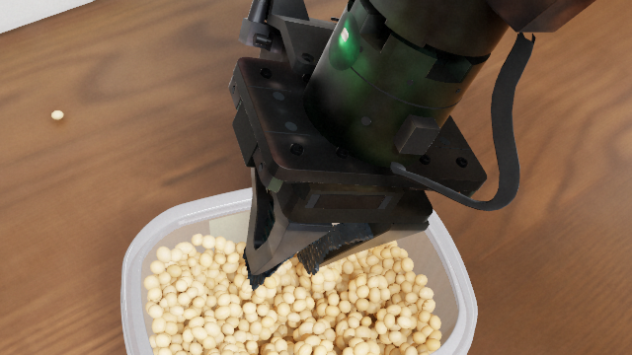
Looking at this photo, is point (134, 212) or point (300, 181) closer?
point (300, 181)

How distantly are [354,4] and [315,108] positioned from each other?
0.044m

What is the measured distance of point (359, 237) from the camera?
13.05 inches

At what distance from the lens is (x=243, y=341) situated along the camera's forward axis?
0.362 meters

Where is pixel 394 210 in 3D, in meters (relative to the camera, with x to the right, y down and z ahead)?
(0.033, 0.014, 0.312)

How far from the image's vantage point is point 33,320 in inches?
15.76

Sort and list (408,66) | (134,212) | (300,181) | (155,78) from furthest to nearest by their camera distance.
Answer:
1. (155,78)
2. (134,212)
3. (300,181)
4. (408,66)

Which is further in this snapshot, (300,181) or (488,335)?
(488,335)

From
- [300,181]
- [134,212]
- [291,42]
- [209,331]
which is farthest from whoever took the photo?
[134,212]

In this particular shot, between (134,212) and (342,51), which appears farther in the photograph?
(134,212)

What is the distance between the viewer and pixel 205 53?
0.553 meters

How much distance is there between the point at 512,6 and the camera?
0.234 m

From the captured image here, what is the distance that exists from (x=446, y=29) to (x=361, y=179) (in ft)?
0.225

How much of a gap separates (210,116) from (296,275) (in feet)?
0.526

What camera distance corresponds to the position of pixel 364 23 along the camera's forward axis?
263 mm

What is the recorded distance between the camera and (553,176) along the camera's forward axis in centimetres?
50.4

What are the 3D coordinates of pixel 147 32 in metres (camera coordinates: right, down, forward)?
(-0.129, -0.112, 0.563)

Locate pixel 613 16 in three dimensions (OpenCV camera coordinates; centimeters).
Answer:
(25.5, -13.8, 63.0)

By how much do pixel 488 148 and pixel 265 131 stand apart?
0.276m

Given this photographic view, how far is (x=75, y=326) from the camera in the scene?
0.400 meters

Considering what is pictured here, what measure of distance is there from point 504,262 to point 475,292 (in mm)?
31

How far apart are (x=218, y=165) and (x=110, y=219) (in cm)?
7.9

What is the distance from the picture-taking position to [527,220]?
0.477 m
